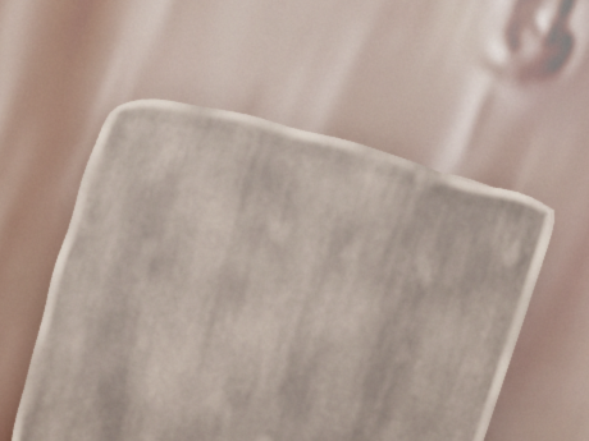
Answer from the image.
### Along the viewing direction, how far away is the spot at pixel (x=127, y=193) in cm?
Roughly 7.5 cm.

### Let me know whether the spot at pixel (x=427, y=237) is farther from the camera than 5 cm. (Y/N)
Y

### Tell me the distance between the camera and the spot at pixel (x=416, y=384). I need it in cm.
7.9 cm, roughly.

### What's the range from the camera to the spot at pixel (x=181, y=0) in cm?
It's roughly 8.4 cm from the lens.

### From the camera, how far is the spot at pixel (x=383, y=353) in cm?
Looks like 7.9 cm.

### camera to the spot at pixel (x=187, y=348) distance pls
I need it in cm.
Around 7.3 cm.

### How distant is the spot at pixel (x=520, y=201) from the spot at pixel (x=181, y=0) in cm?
6.5 cm

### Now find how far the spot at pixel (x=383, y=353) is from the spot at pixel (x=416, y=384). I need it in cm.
Somewhere around 0.8 cm.

